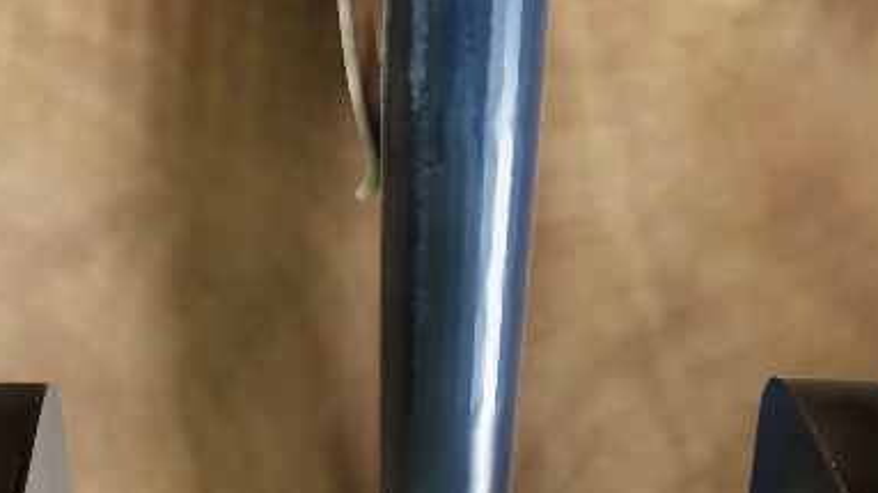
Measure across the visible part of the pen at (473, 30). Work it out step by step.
Physical size ≈ 1.5 cm
Endpoints: (339, 25), (547, 34)
Size in the image = √((547 - 339)² + (34 - 25)²) = 208 px
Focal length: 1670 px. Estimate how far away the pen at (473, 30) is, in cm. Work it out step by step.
Depth = focal length × physical size / size in the image = 1670 × 1.5 / 208 = 12.0 cm
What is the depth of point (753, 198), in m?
0.133
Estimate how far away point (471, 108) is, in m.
0.115
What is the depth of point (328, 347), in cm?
14.0
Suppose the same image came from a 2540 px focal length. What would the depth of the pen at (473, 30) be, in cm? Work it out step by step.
Depth = focal length × physical size / size in the image = 2540 × 1.5 / 208 = 18.3 cm
